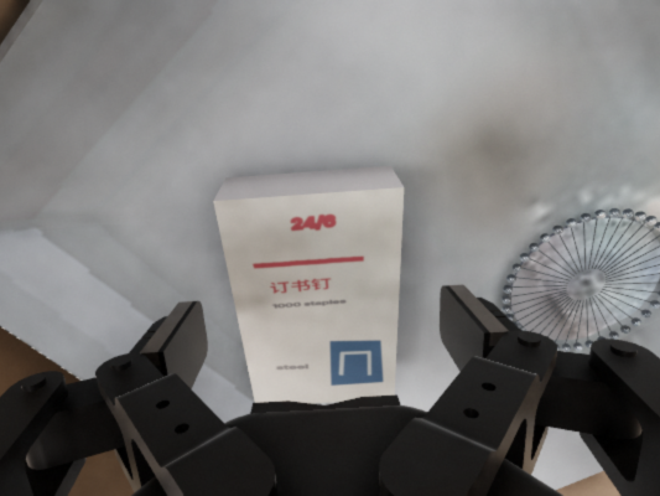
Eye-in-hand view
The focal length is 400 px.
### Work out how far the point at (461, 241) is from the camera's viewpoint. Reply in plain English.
The z-distance from the camera to the point at (461, 241) is 18.6 cm.

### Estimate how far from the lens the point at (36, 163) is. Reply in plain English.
The depth of the point at (36, 163) is 13.8 cm.

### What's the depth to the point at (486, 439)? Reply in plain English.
The point at (486, 439) is at a depth of 6.4 cm.

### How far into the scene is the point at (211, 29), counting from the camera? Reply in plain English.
From where the picture was taken, the point at (211, 29) is about 13.1 cm away.

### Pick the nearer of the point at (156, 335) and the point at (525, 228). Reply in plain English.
Of the point at (156, 335) and the point at (525, 228), the shallower in depth is the point at (156, 335).

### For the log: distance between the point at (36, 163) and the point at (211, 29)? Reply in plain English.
The point at (36, 163) and the point at (211, 29) sit about 7.8 cm from each other.

